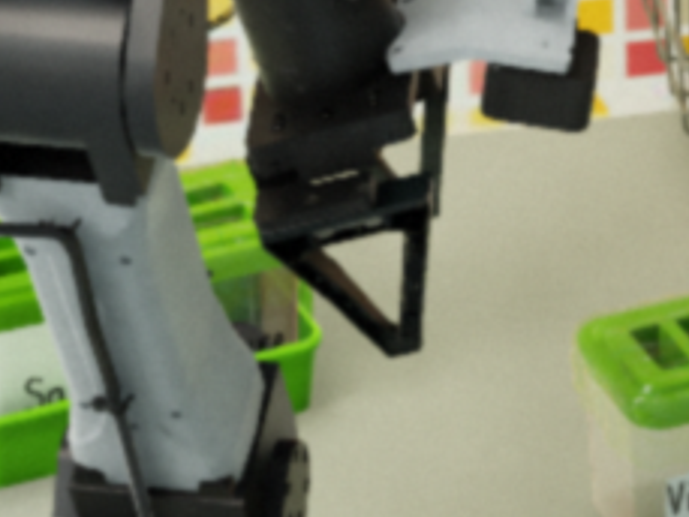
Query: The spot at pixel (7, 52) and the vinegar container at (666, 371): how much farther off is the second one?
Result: About 1.2 ft.
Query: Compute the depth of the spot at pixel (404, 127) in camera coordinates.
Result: About 6.2 ft.
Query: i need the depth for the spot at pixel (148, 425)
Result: About 5.9 ft.
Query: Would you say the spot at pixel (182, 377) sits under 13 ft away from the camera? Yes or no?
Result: Yes.
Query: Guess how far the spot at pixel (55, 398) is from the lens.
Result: About 6.9 ft.
